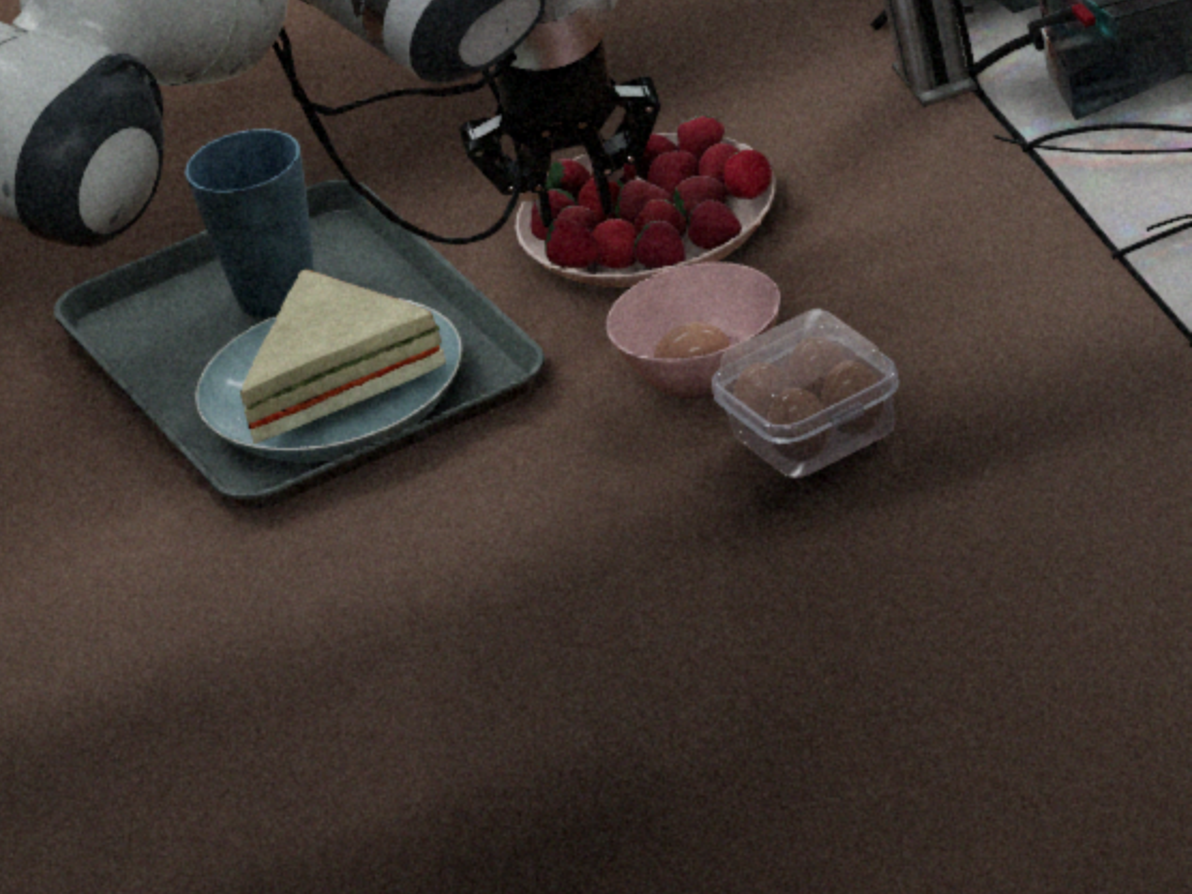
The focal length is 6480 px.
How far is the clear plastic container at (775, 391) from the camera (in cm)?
422.6
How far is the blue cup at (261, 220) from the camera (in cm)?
446.7
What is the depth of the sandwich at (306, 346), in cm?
446.9
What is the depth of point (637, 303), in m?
4.380
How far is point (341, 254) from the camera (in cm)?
458.2
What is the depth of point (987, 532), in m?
4.136
